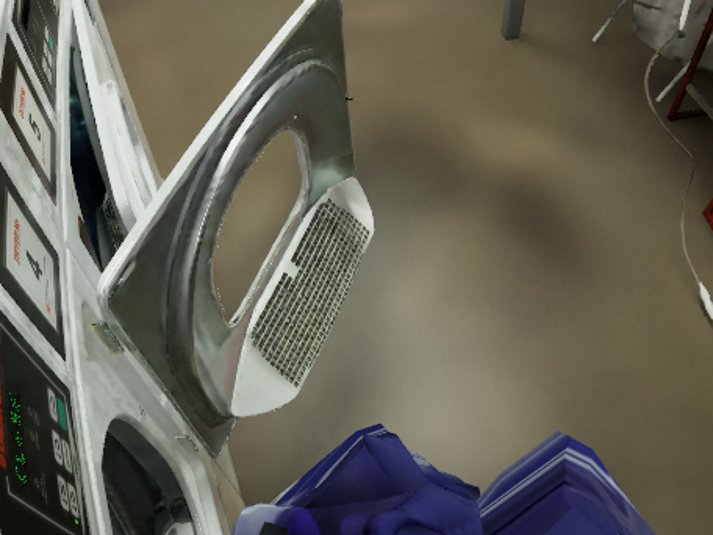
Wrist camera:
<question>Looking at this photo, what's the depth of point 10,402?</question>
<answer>38.6 cm</answer>
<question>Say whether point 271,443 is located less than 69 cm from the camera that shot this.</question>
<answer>no</answer>
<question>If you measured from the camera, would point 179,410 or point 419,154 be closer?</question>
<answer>point 179,410</answer>
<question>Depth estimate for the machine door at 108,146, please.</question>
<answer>75.0 cm</answer>
